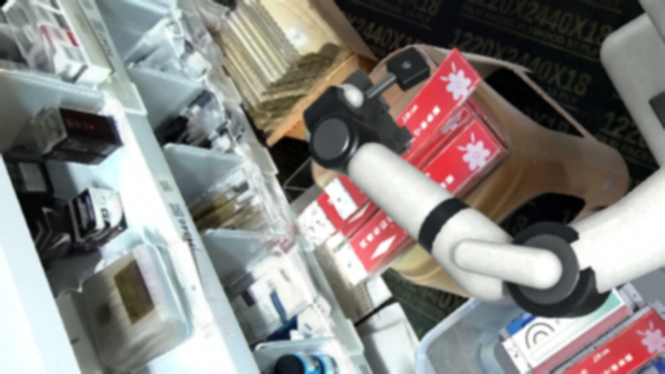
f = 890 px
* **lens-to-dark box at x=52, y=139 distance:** 1.31 m
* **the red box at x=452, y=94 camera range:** 1.20 m
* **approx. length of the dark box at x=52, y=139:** 0.13 m
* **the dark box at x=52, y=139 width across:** 0.08 m
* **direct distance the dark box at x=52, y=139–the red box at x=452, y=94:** 0.59 m
